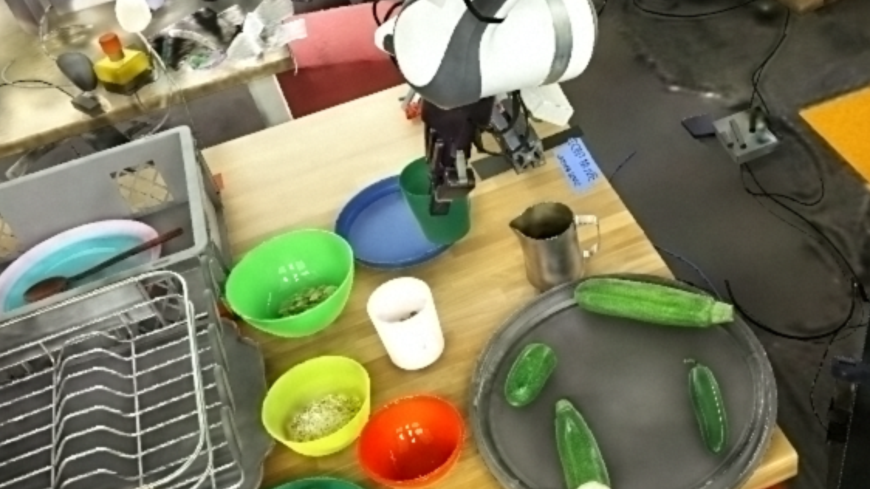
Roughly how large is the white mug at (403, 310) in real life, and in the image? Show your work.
Physical size ≈ 10.6 cm
Opposite edges: (389, 281), (430, 363)
Size in pixels = √((430 − 389)² + (363 − 281)²) = 92 px
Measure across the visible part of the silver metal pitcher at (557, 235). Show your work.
Physical size ≈ 10.0 cm
Opposite edges: (546, 203), (573, 280)
Size in pixels = √((573 − 546)² + (280 − 203)²) = 82 px
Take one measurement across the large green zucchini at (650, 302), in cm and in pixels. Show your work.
Physical size ≈ 18.6 cm
Opposite edges: (576, 289), (733, 317)
Size in pixels = √((733 − 576)² + (317 − 289)²) = 159 px
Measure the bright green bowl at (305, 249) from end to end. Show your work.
Physical size ≈ 15.8 cm
Opposite edges: (226, 283), (351, 283)
Size in pixels = 351 − 226 = 125 px
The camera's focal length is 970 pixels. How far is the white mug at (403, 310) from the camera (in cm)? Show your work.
Distance from the camera = focal length × physical size / size in pixels = 970 × 10.6 / 92 = 111.8 cm
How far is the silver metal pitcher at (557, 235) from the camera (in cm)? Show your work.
Distance from the camera = focal length × physical size / size in pixels = 970 × 10.0 / 82 = 118.3 cm
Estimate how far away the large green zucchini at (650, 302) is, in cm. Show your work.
Distance from the camera = focal length × physical size / size in pixels = 970 × 18.6 / 159 = 113.5 cm
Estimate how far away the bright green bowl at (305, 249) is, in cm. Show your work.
Distance from the camera = focal length × physical size / size in pixels = 970 × 15.8 / 125 = 122.6 cm
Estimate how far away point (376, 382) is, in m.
1.12
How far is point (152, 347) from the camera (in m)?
1.18
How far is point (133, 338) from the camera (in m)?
1.16
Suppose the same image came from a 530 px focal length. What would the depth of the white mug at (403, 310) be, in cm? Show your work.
Distance from the camera = focal length × physical size / size in pixels = 530 × 10.6 / 92 = 61.1 cm
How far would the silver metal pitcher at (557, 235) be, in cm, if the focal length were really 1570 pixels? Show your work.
Distance from the camera = focal length × physical size / size in pixels = 1570 × 10.0 / 82 = 191.5 cm
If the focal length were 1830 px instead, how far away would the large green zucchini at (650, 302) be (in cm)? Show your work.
Distance from the camera = focal length × physical size / size in pixels = 1830 × 18.6 / 159 = 214.1 cm
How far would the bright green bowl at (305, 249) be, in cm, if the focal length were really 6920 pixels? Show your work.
Distance from the camera = focal length × physical size / size in pixels = 6920 × 15.8 / 125 = 874.7 cm
